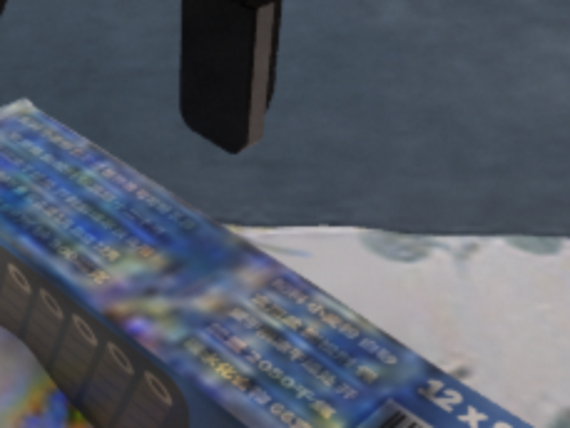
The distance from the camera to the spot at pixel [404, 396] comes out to twenty-three centimetres.
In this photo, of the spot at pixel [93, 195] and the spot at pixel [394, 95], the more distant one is the spot at pixel [394, 95].
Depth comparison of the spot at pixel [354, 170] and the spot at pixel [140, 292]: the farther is the spot at pixel [354, 170].
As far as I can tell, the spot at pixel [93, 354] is twenty-five centimetres from the camera.
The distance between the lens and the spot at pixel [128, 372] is twenty-four centimetres.
